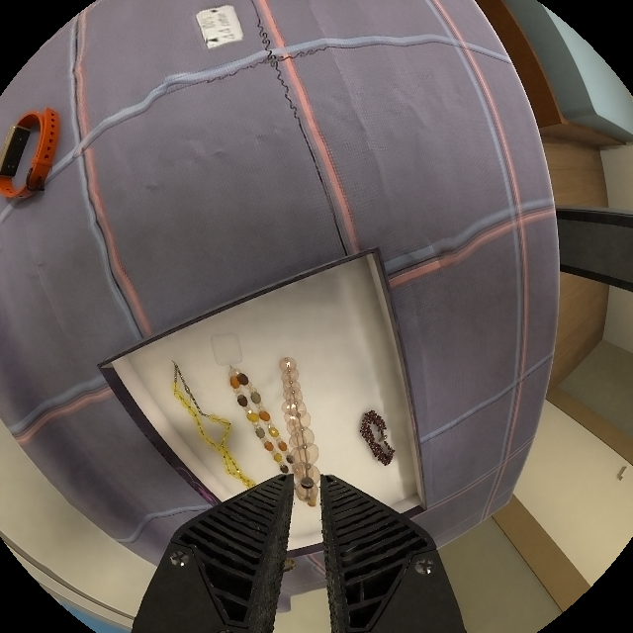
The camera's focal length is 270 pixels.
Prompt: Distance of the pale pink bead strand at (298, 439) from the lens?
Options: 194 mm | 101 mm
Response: 101 mm

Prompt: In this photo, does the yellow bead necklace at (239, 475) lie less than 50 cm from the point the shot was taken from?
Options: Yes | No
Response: Yes

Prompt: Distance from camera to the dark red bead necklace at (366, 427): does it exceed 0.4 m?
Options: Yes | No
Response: No

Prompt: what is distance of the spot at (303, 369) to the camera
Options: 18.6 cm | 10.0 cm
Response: 18.6 cm

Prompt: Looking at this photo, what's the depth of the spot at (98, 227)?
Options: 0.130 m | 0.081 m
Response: 0.130 m

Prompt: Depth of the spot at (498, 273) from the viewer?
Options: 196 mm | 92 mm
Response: 196 mm

